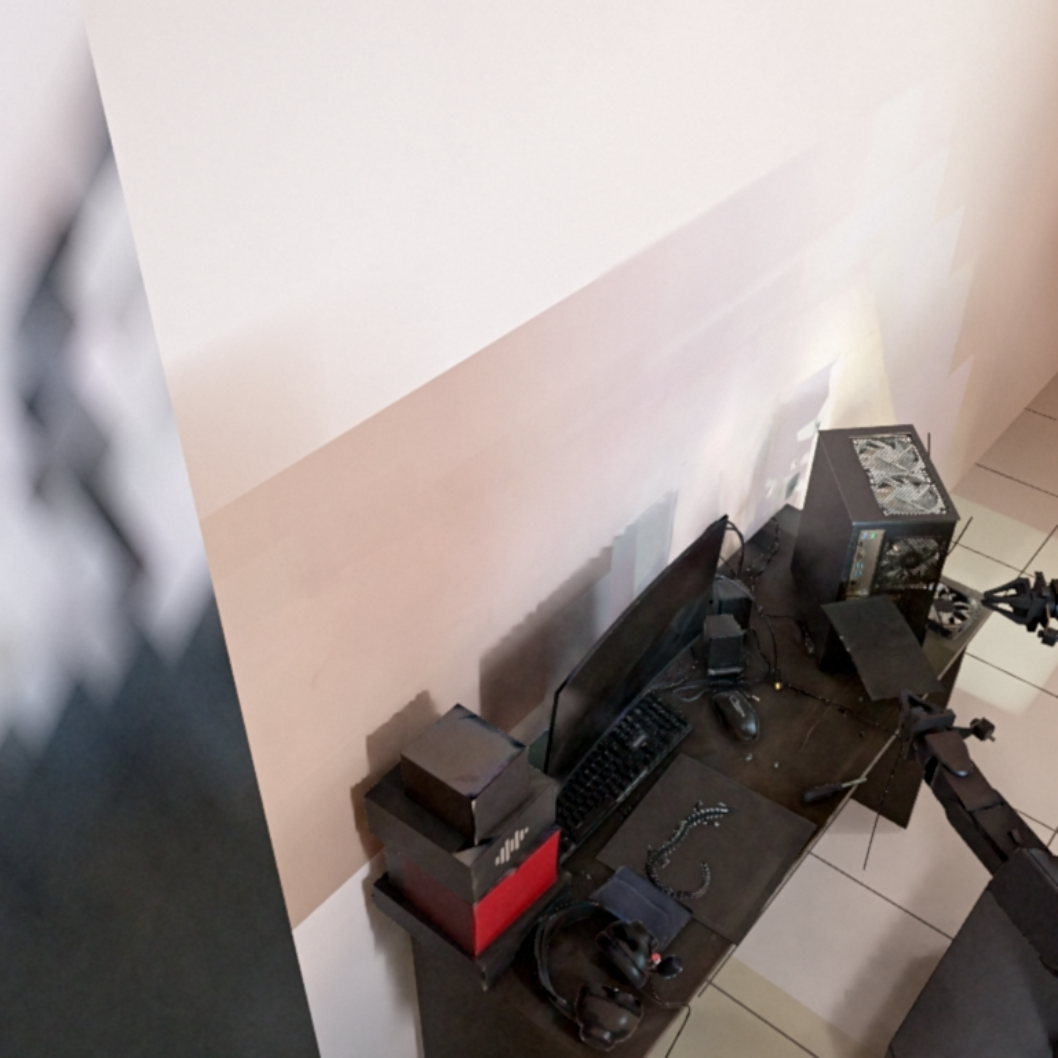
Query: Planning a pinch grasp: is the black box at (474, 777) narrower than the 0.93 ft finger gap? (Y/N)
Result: Y
